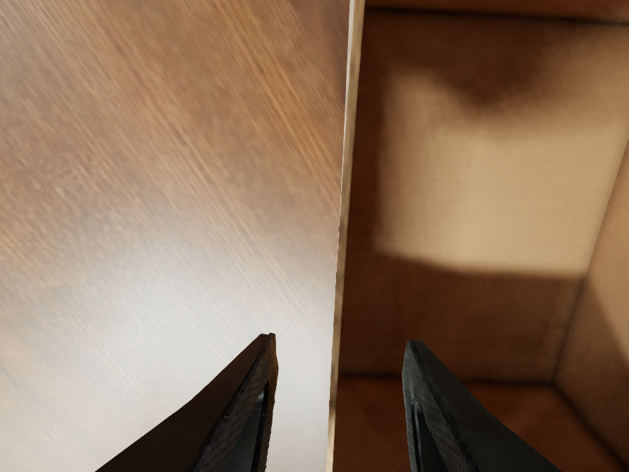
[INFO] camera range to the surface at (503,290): 18 centimeters
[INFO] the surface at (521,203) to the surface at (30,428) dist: 31 centimeters
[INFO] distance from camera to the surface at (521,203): 16 centimeters
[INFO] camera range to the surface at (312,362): 20 centimeters
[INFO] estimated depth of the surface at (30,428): 23 centimeters
